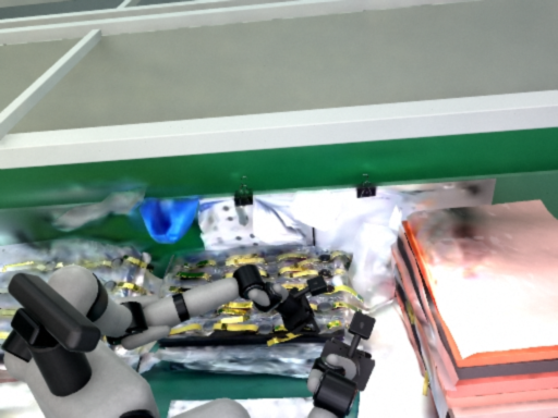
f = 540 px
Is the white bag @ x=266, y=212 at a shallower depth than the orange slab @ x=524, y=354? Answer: no
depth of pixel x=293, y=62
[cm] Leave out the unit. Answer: 147
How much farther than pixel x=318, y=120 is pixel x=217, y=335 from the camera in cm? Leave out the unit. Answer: 54
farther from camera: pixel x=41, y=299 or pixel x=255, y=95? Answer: pixel x=255, y=95
